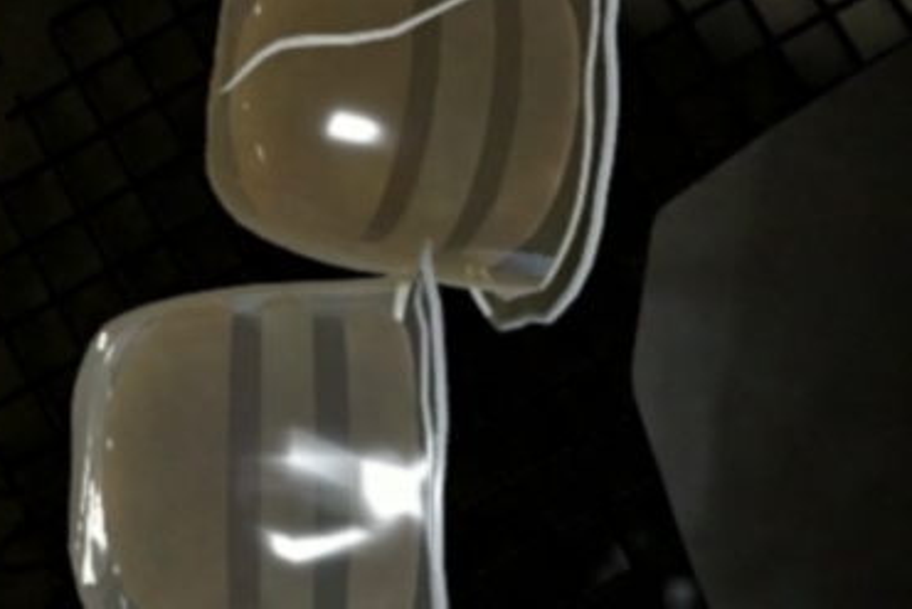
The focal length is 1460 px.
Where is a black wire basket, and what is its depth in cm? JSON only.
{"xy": [684, 18], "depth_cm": 13.9}
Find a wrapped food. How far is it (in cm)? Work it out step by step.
Position in the image: (351, 149)
Opposite edges: (207, 101), (618, 106)
Apparent span = √((618 − 207)² + (106 − 101)²) = 411 px
Real span ≈ 3.2 cm
Distance from the camera = focal length × real span ÷ apparent span = 1460 × 3.2 ÷ 411 = 11.4 cm
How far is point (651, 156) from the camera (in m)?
0.141
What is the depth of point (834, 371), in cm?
5.4
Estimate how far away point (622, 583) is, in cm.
13.5
